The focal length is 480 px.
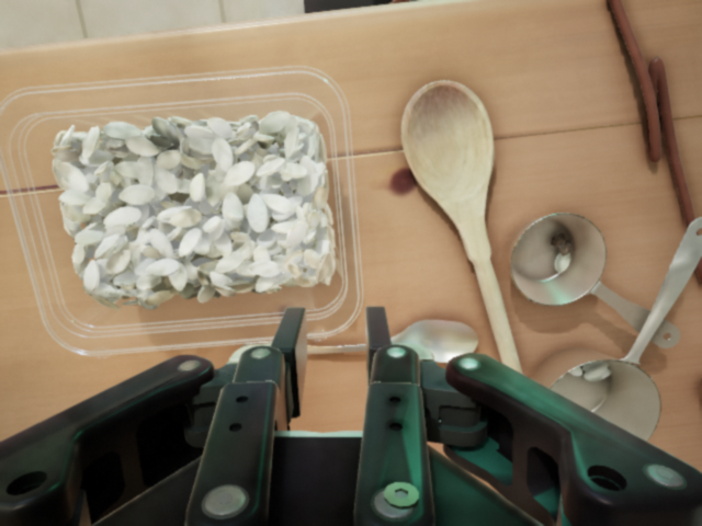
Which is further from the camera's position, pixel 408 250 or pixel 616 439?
pixel 408 250

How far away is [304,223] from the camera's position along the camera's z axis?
26.9cm

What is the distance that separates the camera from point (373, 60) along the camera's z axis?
0.978ft

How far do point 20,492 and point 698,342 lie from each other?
0.42 metres

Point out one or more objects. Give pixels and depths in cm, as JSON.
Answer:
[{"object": "wooden spoon", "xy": [462, 164], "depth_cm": 31.0}, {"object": "pumpkin seed", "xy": [142, 193], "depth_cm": 26.8}]

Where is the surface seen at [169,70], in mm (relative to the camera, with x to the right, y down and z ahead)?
(-111, -118, 297)

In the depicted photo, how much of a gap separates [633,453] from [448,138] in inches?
9.71

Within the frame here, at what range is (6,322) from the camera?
1.113 feet

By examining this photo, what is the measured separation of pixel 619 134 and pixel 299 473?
316 mm

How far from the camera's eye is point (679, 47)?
0.30m

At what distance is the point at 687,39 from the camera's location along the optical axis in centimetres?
29.9

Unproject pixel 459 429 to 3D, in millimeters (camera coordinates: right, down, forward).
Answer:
(27, 42, 122)

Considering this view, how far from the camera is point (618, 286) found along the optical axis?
1.126ft

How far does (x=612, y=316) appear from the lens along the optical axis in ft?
1.15

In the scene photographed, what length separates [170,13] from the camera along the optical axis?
3.526ft

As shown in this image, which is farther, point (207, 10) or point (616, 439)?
point (207, 10)

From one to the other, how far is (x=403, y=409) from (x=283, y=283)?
0.21 m

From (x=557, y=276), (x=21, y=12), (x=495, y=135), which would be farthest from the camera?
(x=21, y=12)
